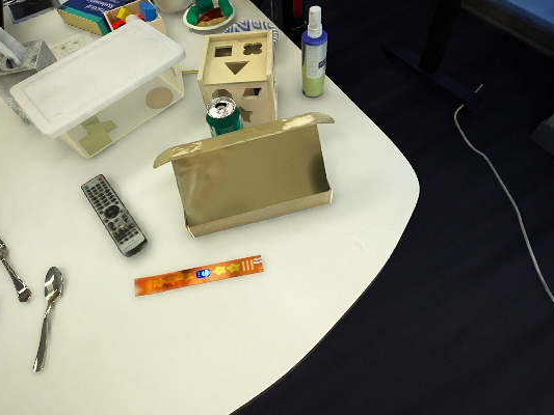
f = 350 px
- Tell me the distance from the viewpoint to pixel (551, 94). (Unit: cm)
- about 178.0 centimetres
- the white plate near (220, 24) or the tissue box near (11, 56) nearer to camera
- the tissue box
- What depth would a depth sensor at the camera report for the silver spoon near (51, 282) in cm?
- about 60.4 centimetres
- Please identify which of the cardboard box near (239, 182) and pixel (466, 208) is nearest the camera.
- the cardboard box near (239, 182)
- Of the orange packet near (204, 276) and pixel (319, 1), which is a longer way from the camera?
- pixel (319, 1)
- Measure pixel (319, 1) to the cardboard box near (239, 182), straight line. (Unit: cm)
- about 223.9 centimetres
